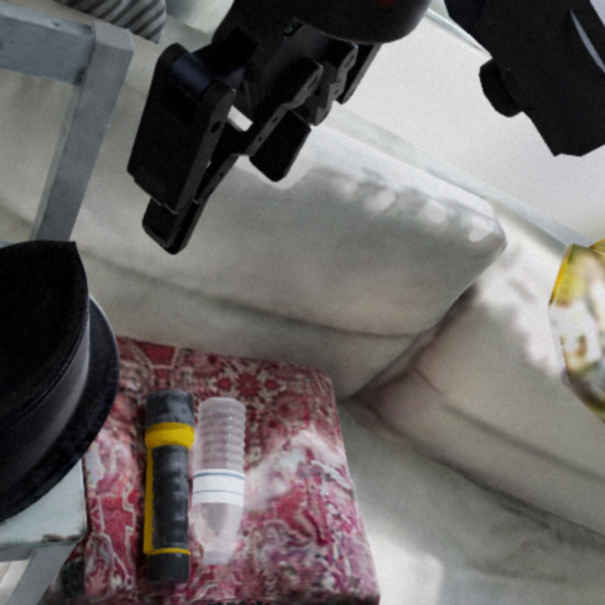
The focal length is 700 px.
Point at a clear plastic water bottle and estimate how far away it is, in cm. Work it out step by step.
Location: (224, 440)
Endpoints: (214, 550), (223, 397)
Apparent size = √((223 − 214)² + (550 − 397)²) = 153 px
Physical size ≈ 18.0 cm
Depth = focal length × physical size ÷ apparent size = 700 × 18.0 ÷ 153 = 82.4 cm
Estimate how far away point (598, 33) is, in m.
0.161
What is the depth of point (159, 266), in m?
0.914
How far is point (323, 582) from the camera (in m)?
0.816
